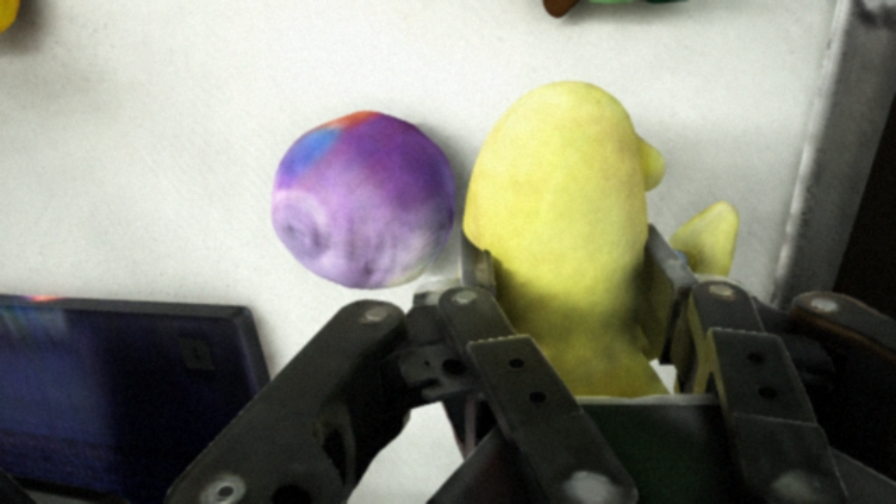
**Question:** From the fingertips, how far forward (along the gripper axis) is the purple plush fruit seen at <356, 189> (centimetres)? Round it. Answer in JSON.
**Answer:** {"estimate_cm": 3}

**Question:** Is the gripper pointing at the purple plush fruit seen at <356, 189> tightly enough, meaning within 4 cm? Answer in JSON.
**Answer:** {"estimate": false}

